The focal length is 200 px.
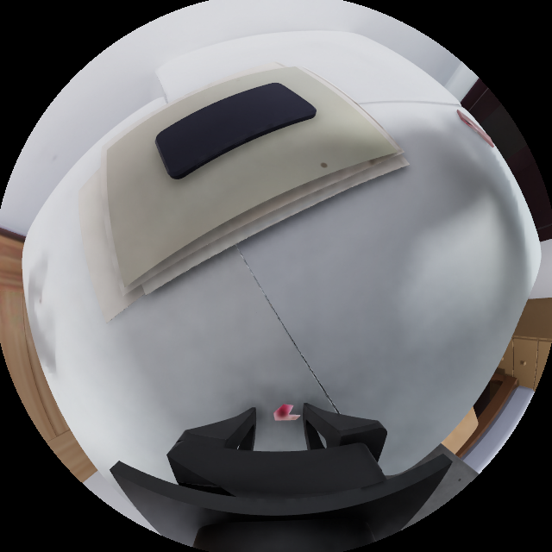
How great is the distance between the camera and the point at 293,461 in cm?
4.3

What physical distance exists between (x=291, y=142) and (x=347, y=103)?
0.096m

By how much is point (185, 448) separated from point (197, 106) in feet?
0.838

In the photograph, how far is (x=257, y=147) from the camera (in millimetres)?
127

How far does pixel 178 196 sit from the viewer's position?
12.3cm

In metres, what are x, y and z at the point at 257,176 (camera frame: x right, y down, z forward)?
(-0.013, -0.069, 0.123)

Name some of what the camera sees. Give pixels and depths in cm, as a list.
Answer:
- phone [262, 107]: 12.3 cm

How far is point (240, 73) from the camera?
151mm

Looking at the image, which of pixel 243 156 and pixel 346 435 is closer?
pixel 346 435

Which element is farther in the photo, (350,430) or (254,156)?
(254,156)

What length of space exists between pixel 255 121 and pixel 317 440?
9.11 inches

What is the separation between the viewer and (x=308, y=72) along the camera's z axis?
148mm

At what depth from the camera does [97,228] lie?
13.4cm

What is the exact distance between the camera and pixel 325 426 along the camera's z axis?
0.067m

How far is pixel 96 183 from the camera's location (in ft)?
0.461

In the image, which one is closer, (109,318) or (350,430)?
(350,430)

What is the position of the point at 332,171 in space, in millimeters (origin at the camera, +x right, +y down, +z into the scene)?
(41, -76, 123)

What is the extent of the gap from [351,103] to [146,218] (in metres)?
0.228
